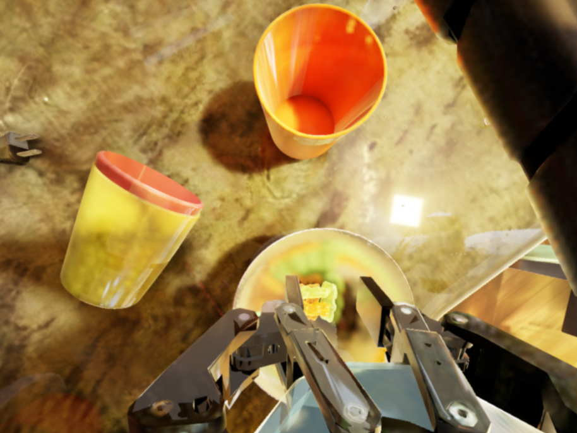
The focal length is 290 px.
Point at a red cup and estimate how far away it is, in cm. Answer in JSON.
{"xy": [149, 180], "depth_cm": 23.6}
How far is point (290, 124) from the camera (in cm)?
24.5
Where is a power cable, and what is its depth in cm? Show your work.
Position in the image: (14, 150)
Edge pixels: (9, 161), (11, 131)
Span in pixels = sqrt((11 - 9)**2 + (161 - 131)**2) = 30 px
Physical span ~ 2.4 cm
Distance = focal length * physical span / span in pixels = 290 * 2.4 / 30 = 23.2 cm
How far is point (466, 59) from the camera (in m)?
0.03
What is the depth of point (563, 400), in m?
0.08
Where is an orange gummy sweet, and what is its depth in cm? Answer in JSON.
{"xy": [321, 307], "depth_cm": 23.1}
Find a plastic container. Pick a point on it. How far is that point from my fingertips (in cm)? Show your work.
Where the fingertips would meet: at (326, 291), depth ~ 17.0 cm
Plastic container: at (338, 72), depth ~ 20.6 cm
Forward = object depth - fingertip depth = 20.6 - 17.0 = 3.6 cm
Right of the fingertips ~ 1.6 cm
Down from the fingertips ~ -14.7 cm
Straight-line distance = sqrt(forward**2 + right**2 + down**2) = sqrt(3.6**2 + 1.6**2 + (-14.7)**2) = 15.2 cm
